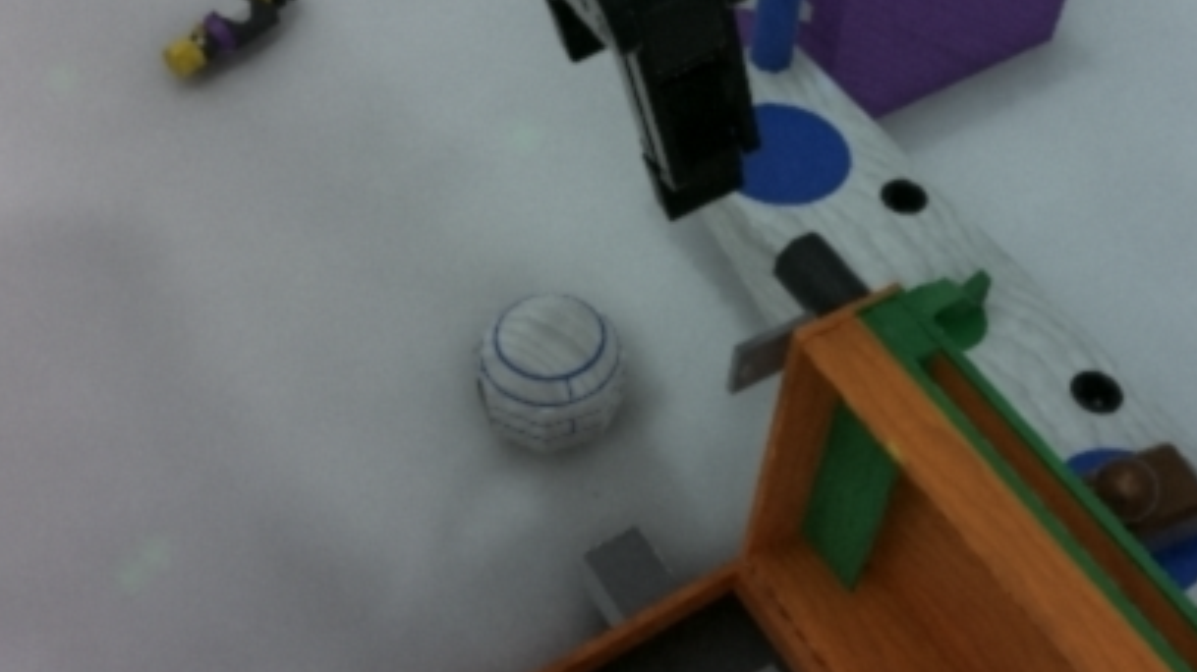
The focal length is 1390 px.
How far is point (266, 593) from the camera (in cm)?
34.2
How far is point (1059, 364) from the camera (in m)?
0.36
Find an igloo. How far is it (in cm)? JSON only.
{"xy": [546, 361], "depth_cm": 36.2}
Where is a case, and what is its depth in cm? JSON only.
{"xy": [983, 644], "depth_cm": 31.0}
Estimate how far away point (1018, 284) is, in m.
0.38
